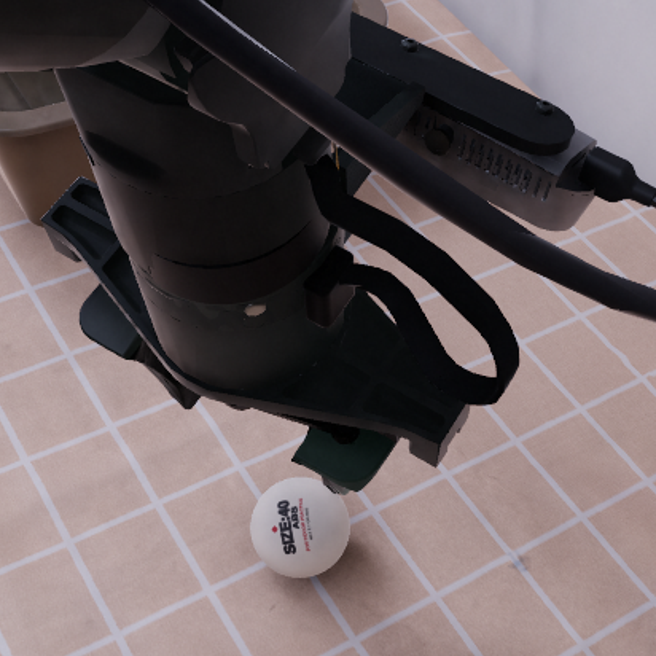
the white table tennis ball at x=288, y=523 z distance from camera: 44 centimetres.
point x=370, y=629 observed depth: 45 centimetres.
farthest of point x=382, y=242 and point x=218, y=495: Point x=218, y=495.
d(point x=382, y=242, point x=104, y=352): 32 centimetres.
